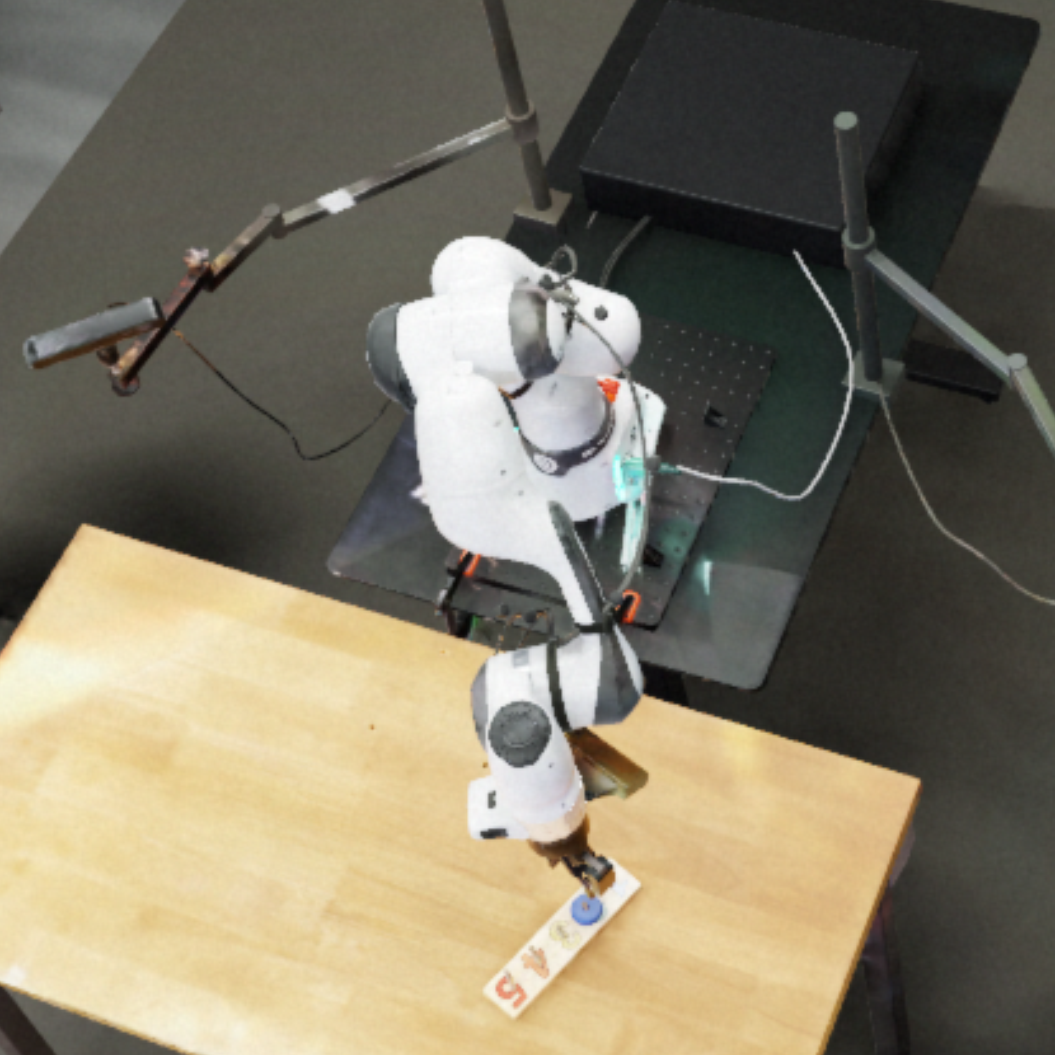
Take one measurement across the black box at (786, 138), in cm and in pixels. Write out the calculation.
Real size ≈ 41.4 cm
Endpoints: (615, 97), (891, 164)
Size in the image = √((891 - 615)² + (164 - 97)²) = 284 px
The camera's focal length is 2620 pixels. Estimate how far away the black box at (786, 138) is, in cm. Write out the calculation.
Distance from the camera = focal length · real size / size in the image = 2620 · 41.4 / 284 = 381.9 cm
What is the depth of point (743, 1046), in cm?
299.1
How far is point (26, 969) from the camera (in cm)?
313.7
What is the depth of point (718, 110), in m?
3.777
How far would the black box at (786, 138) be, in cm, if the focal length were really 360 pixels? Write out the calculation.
Distance from the camera = focal length · real size / size in the image = 360 · 41.4 / 284 = 52.5 cm
